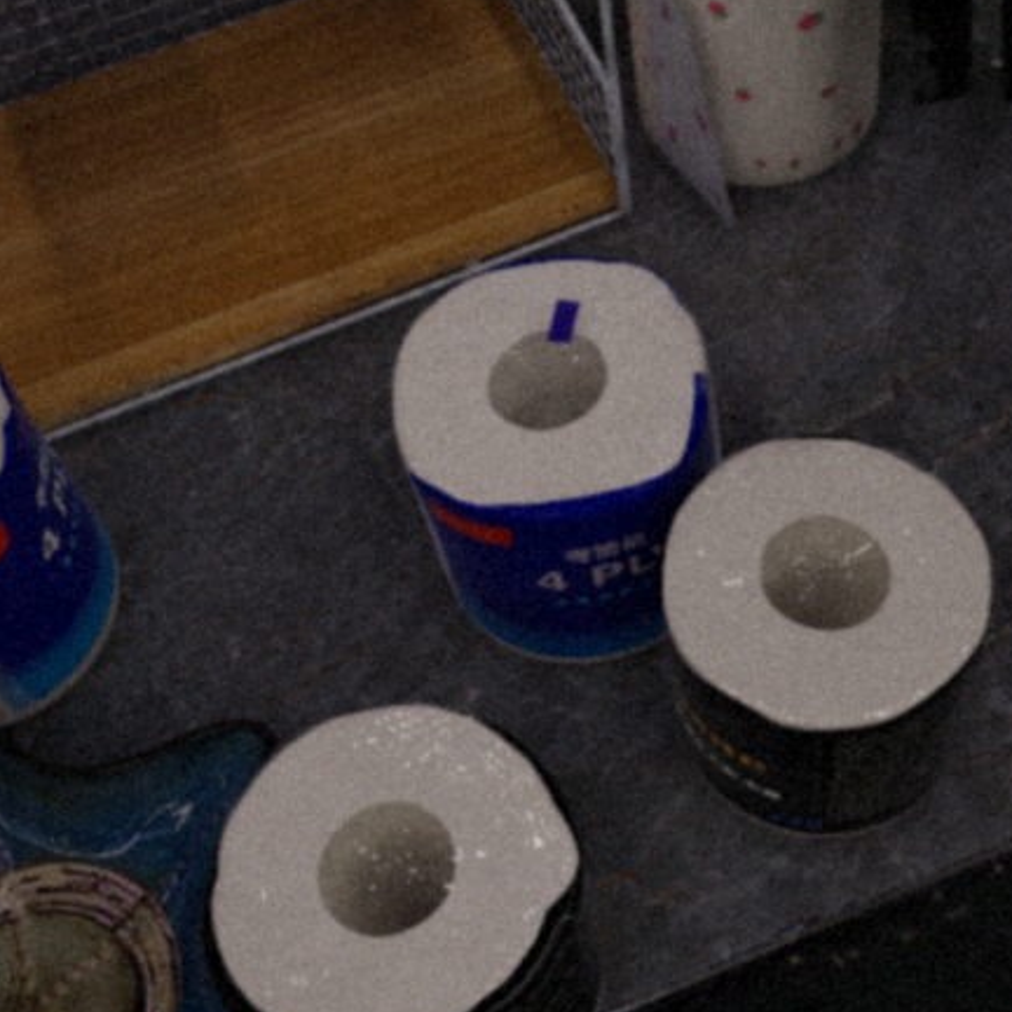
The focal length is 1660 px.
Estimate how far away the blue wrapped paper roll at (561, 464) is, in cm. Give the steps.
True size ≈ 14.7 cm
Opposite edges: (530, 260), (592, 662)
Apparent size = √((592 − 530)² + (662 − 260)²) = 407 px
Depth = focal length × true size / apparent size = 1660 × 14.7 / 407 = 60.0 cm
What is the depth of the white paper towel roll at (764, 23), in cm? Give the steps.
True size ≈ 10.4 cm
Opposite edges: (630, 23), (880, 23)
Apparent size = 880 − 630 = 250 px
Depth = focal length × true size / apparent size = 1660 × 10.4 / 250 = 69.1 cm
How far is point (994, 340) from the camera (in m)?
0.679
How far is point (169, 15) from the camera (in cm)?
83.5
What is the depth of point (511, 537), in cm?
53.7
